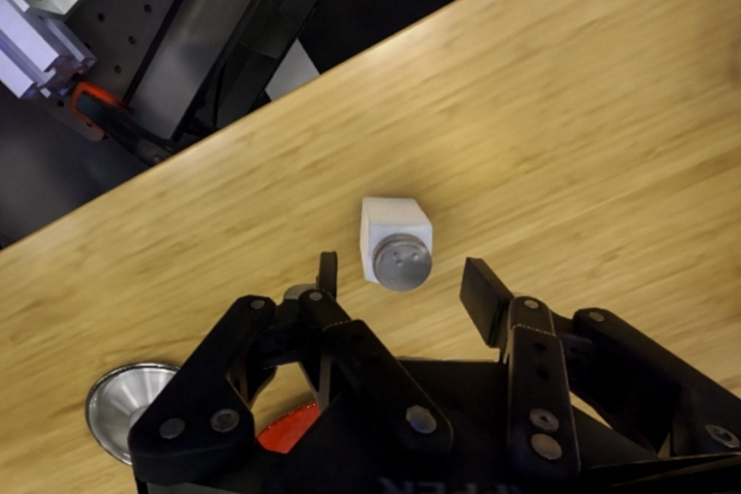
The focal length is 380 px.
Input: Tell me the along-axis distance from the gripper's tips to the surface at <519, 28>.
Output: 81 millimeters
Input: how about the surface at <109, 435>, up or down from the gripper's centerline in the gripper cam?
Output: down
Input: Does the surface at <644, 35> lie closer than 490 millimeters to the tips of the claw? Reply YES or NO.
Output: YES
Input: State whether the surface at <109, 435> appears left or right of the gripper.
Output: left
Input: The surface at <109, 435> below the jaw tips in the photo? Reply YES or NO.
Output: YES
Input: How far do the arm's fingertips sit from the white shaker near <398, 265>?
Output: 11 millimeters
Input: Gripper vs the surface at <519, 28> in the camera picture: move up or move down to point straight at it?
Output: up
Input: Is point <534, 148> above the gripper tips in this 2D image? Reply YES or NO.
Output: YES
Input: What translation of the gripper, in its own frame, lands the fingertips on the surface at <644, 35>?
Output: right by 146 millimeters, then up by 106 millimeters, then forward by 81 millimeters
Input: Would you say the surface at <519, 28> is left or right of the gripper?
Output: right
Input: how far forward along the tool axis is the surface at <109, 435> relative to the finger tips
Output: 77 millimeters
